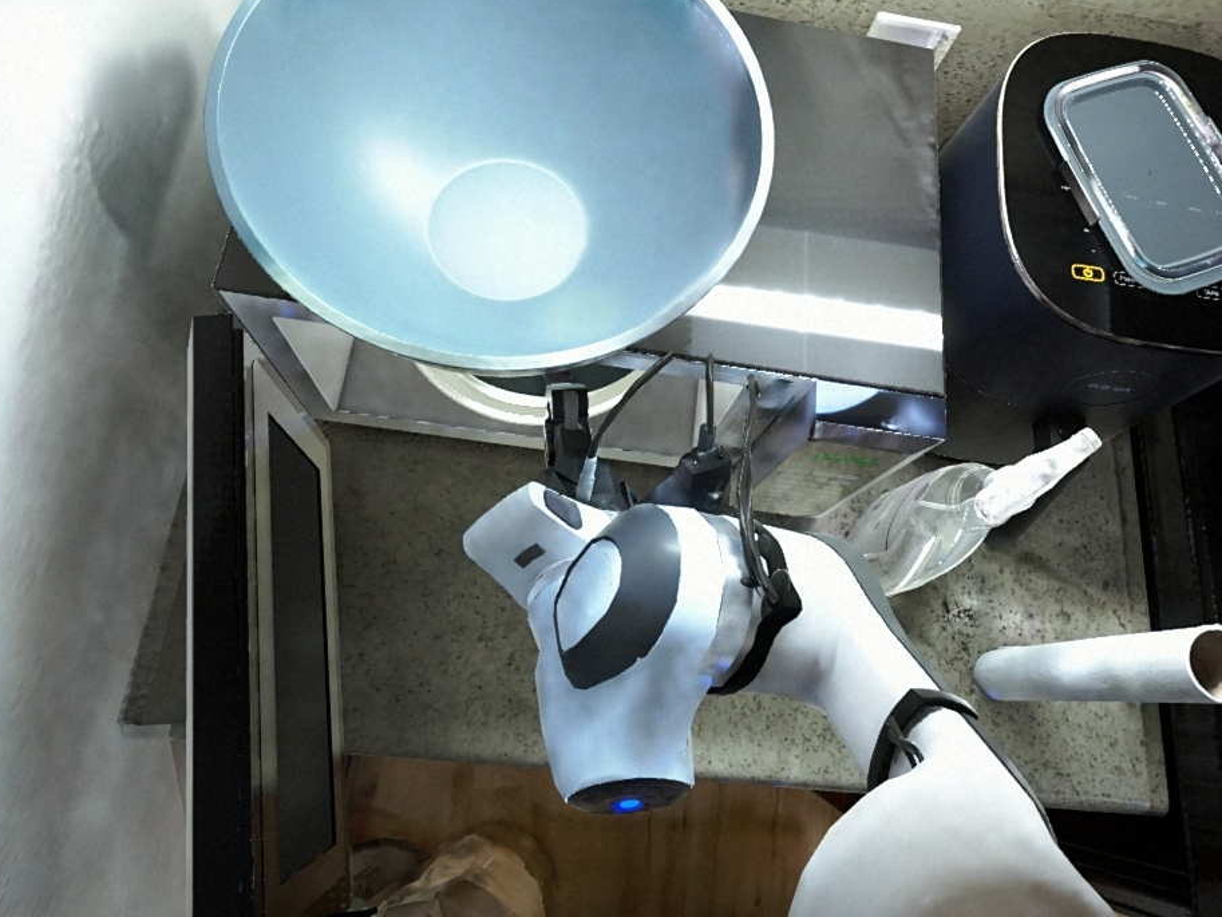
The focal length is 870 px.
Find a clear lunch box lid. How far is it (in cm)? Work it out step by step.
Location: (1167, 218)
Edges: (1096, 71), (1213, 282)
Apparent size = √((1213 − 1096)² + (282 − 71)²) = 241 px
True size ≈ 18.1 cm
Depth = focal length × true size ÷ apparent size = 870 × 18.1 ÷ 241 = 65.3 cm
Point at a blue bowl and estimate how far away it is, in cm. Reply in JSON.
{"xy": [376, 172], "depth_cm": 55.4}
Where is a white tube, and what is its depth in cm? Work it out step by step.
Location: (1132, 671)
Edges: (1114, 635), (1114, 701)
Apparent size = 701 − 635 = 66 px
True size ≈ 4.7 cm
Depth = focal length × true size ÷ apparent size = 870 × 4.7 ÷ 66 = 62.0 cm
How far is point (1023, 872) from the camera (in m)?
0.270
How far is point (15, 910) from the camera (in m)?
0.515
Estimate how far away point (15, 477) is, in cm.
45.9
